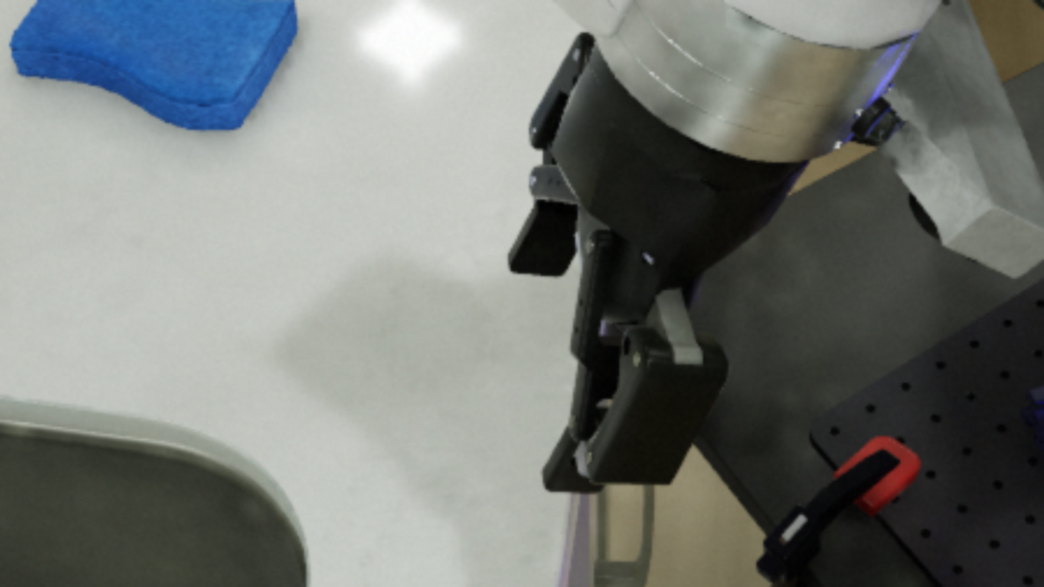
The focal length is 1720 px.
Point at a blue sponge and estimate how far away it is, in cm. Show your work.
Location: (126, 40)
Endpoints: (30, 10), (273, 72)
Size in pixels = sqrt((273 - 30)^2 + (72 - 10)^2) = 251 px
Physical size: about 11.9 cm
Distance = focal length * physical size / size in pixels = 1720 * 11.9 / 251 = 81.5 cm
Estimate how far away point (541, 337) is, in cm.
74.6
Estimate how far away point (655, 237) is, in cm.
50.7
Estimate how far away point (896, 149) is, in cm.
50.8
